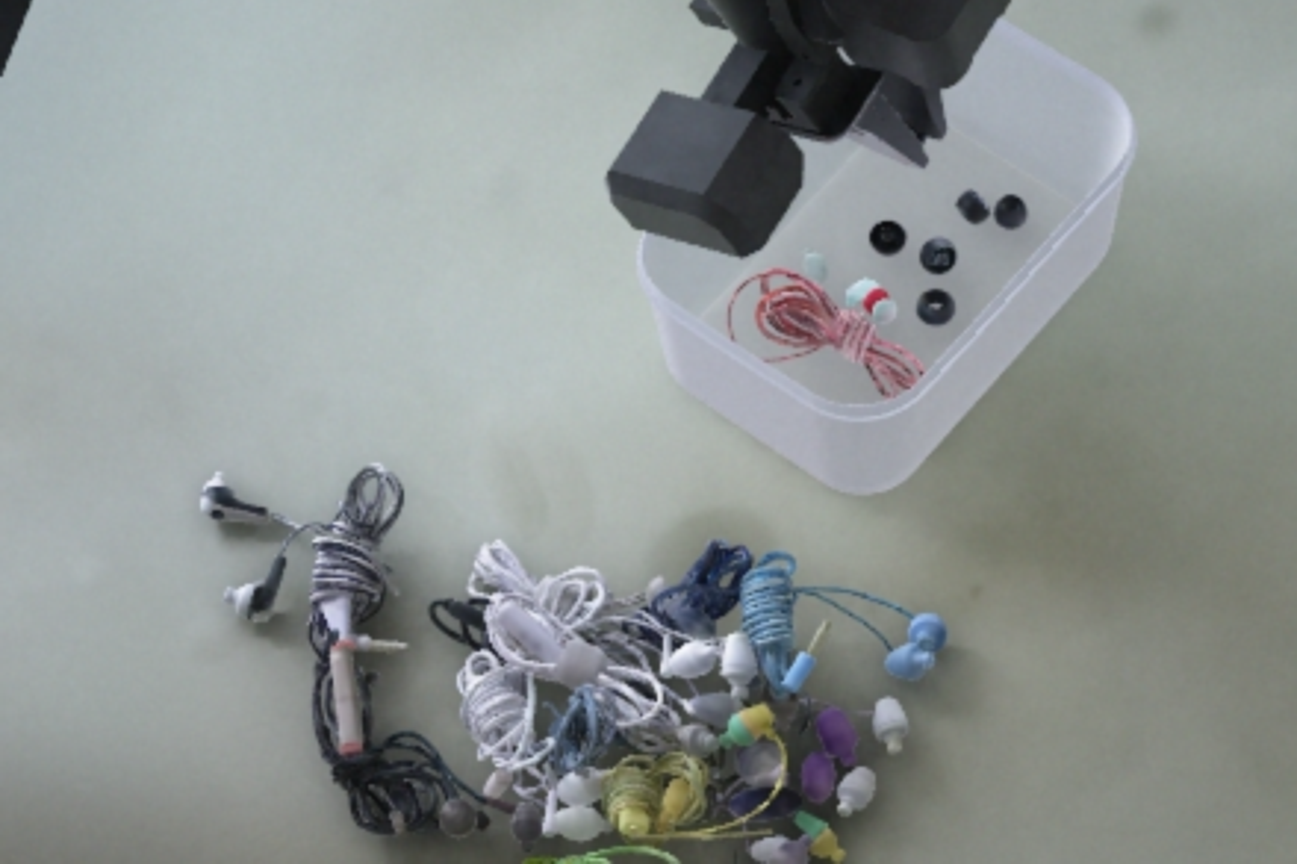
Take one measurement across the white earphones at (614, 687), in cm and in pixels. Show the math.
Actual size ≈ 8.5 cm
Edges: (489, 626), (718, 738)
Size in the image = sqrt((718 - 489)^2 + (738 - 626)^2) = 255 px
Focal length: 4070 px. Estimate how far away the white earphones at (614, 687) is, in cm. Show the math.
Distance = focal length * actual size / size in the image = 4070 * 8.5 / 255 = 135.7 cm
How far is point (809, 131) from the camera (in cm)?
134.6
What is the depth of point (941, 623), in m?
1.382
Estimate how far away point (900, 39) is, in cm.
128.2
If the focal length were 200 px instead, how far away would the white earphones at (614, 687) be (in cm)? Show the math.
Distance = focal length * actual size / size in the image = 200 * 8.5 / 255 = 6.7 cm
